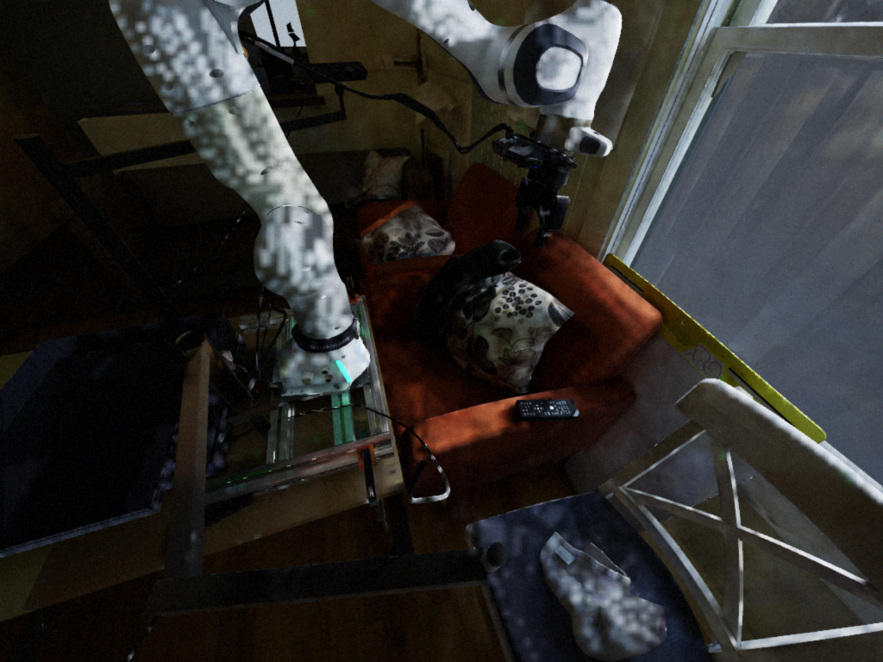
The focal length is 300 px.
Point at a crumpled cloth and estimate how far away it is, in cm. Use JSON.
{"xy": [591, 597], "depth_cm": 60.7}
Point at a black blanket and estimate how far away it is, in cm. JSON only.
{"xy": [427, 314], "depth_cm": 109.0}
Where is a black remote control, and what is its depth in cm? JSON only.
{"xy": [566, 405], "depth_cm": 80.5}
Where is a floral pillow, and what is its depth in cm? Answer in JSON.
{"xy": [521, 311], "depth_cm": 91.8}
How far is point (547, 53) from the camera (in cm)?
40.8
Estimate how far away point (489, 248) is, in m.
0.91
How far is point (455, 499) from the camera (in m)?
1.25
